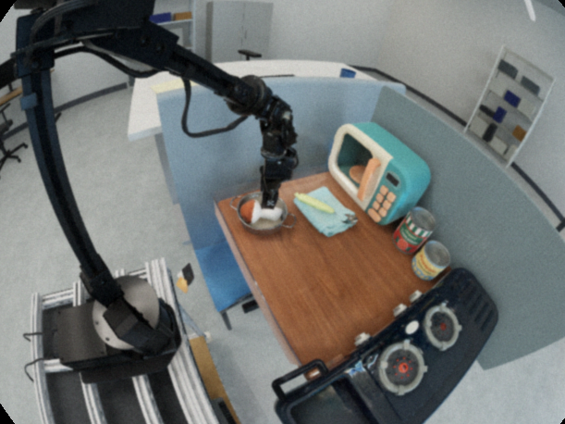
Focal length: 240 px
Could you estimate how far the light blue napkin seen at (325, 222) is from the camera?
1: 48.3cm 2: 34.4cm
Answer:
1: 48.3cm
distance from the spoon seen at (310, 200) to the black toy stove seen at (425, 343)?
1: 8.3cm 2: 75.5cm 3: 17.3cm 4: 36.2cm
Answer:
4: 36.2cm
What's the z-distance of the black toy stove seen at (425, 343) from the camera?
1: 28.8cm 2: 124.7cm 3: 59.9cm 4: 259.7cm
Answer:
1: 28.8cm
